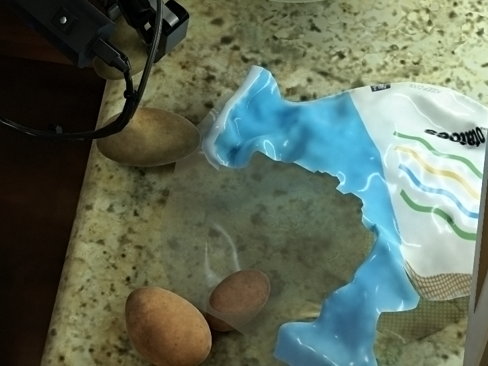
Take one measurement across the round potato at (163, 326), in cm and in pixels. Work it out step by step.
Actual size ~ 7.0 cm
Endpoints: (126, 326), (208, 326)
Size in pixels = 208 - 126 = 82 px
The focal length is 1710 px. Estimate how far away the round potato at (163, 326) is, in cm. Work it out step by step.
Depth = focal length * actual size / size in pixels = 1710 * 7.0 / 82 = 146.0 cm
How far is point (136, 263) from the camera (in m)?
1.50
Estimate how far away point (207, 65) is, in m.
1.60
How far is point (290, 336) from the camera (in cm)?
138.0
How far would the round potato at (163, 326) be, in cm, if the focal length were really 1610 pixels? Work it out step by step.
Depth = focal length * actual size / size in pixels = 1610 * 7.0 / 82 = 137.4 cm
